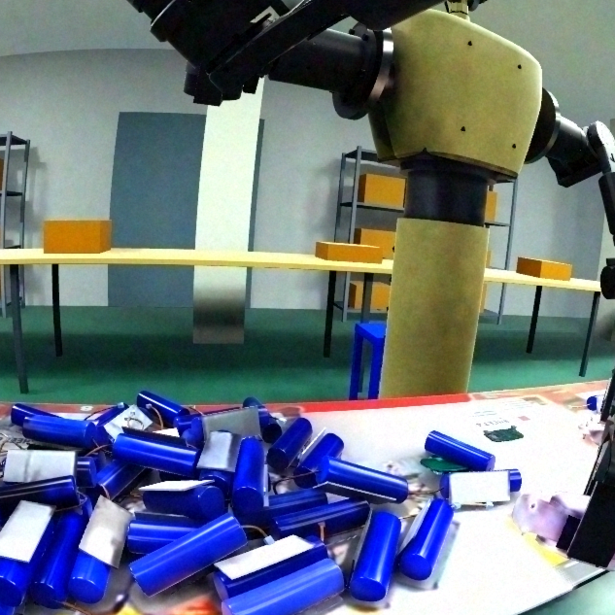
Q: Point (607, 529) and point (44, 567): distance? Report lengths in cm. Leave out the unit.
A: 27.7
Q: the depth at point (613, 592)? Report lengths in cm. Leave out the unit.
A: 17.8
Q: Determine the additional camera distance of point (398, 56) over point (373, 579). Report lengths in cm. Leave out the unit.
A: 35.9
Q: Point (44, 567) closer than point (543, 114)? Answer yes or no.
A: yes
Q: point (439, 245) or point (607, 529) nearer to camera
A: point (607, 529)
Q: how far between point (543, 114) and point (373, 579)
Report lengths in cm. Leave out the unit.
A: 79.8
